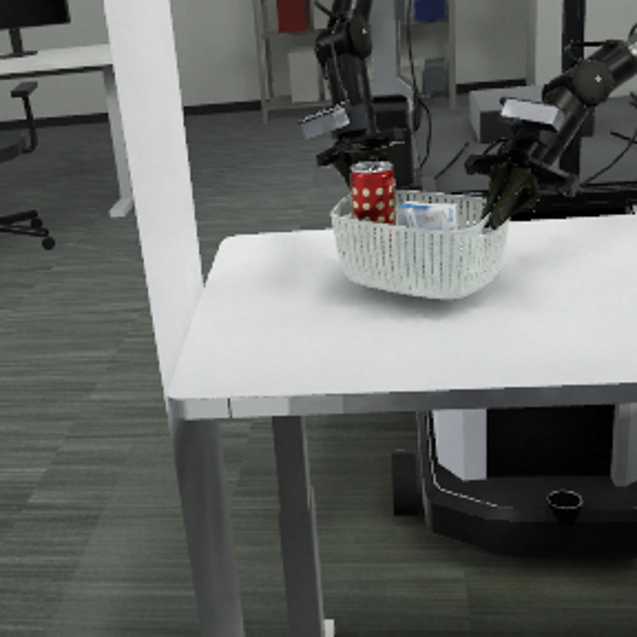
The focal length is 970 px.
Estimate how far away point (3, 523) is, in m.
2.247
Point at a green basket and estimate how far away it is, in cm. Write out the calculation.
Pixel: (461, 282)
Edge pixels: (334, 236), (504, 251)
Span in the image = √((504 − 334)² + (251 − 236)²) = 171 px
True span ≈ 21.5 cm
Depth = focal length × true span ÷ span in the image = 970 × 21.5 ÷ 171 = 122.0 cm
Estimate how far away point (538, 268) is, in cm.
132.7
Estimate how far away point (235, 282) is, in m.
1.408
